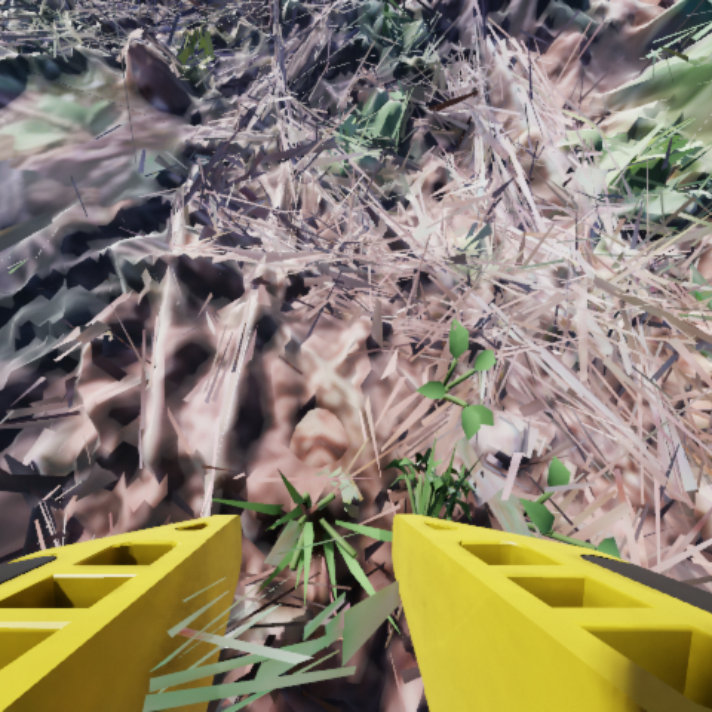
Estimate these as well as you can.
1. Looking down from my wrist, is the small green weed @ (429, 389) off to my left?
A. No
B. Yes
A
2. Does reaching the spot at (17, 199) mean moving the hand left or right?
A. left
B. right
A
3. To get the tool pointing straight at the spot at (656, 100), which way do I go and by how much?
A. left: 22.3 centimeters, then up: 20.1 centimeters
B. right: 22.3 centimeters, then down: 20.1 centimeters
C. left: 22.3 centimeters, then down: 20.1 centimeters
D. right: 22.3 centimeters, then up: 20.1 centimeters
D
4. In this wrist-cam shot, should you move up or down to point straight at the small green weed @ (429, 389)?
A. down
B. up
B
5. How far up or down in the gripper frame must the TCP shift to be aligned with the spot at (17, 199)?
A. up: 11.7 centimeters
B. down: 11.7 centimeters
A
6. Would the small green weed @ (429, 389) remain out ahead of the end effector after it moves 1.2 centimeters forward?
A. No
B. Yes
B
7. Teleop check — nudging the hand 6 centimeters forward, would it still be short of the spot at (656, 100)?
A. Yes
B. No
A
